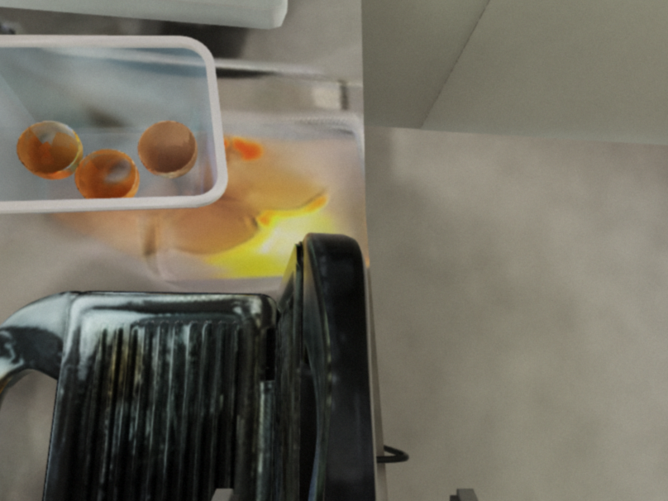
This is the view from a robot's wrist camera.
I want to know how far the spot at pixel x=331, y=271 is from the camera. Roughly is fine. Tell me briefly.
About 19 centimeters.
I want to know how far the spot at pixel x=216, y=21 is from the camera. Roughly is fine. Tell me briefly.
About 47 centimeters.
I want to know how far the spot at pixel x=68, y=345 is from the camera. Roughly is fine. Tell me briefly.
About 34 centimeters.
I want to know how far the spot at pixel x=217, y=393 is from the camera. Roughly is fine. Tell me briefly.
About 34 centimeters.
I want to know how far the spot at pixel x=247, y=424 is from the camera. Roughly is fine. Tell me briefly.
About 35 centimeters.
I want to know how far the spot at pixel x=259, y=457 is from the camera. Roughly is fine. Tell me briefly.
About 34 centimeters.
If you measured straight from the spot at pixel x=247, y=424 to the spot at pixel x=169, y=152 with a ruler, what would you get? Roughly is fine. Answer in a sentence.
They're about 23 centimeters apart.
what depth is the spot at pixel x=169, y=152 at
Roughly is fine. Tell me briefly.
Roughly 44 centimeters from the viewpoint.
